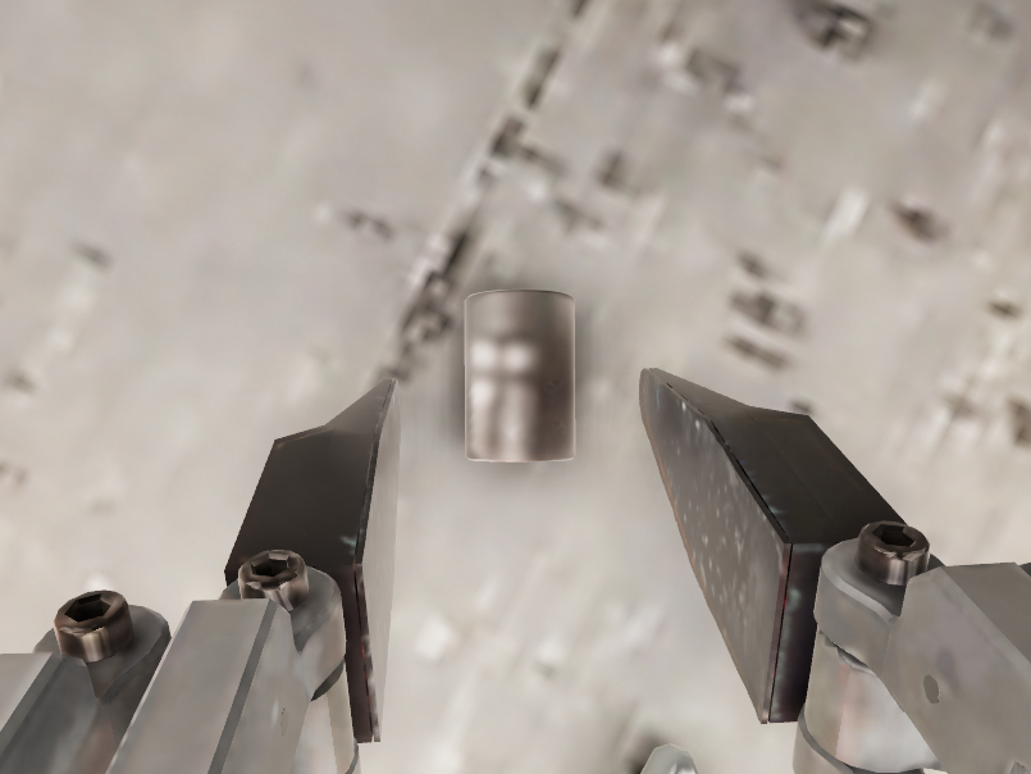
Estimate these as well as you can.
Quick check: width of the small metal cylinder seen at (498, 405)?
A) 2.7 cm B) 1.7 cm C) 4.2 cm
B) 1.7 cm
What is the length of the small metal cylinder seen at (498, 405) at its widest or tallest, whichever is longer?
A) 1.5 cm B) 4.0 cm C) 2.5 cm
C) 2.5 cm
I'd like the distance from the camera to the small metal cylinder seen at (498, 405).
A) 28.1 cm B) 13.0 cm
B) 13.0 cm
